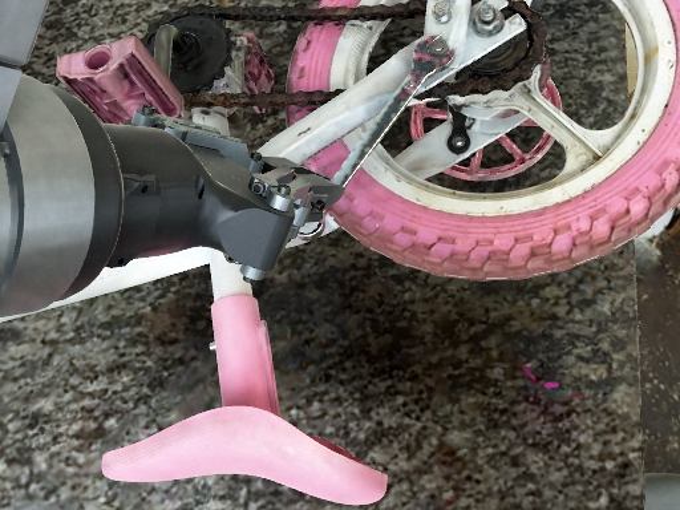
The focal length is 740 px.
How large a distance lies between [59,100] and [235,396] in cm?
24.9

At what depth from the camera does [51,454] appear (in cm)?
57.3

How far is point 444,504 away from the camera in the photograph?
567 mm

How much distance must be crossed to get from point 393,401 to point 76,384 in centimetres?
25.5

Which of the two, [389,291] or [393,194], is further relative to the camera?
[389,291]

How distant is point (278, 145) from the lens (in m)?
0.43

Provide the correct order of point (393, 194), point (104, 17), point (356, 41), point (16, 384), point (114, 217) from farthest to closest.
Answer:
point (104, 17) → point (16, 384) → point (356, 41) → point (393, 194) → point (114, 217)

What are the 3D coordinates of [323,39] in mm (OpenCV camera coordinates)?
(-11, -146, 501)

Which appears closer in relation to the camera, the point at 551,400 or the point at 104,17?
the point at 551,400

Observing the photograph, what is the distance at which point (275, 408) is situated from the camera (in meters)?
0.43

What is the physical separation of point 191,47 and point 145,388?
27.0cm

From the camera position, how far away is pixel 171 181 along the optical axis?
257 millimetres

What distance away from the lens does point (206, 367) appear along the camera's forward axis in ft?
1.97

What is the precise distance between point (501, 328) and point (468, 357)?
38 millimetres

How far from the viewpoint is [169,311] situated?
61.4 centimetres

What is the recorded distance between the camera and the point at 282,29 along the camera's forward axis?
0.71 metres

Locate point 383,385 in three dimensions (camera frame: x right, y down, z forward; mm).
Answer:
(35, 106, 597)
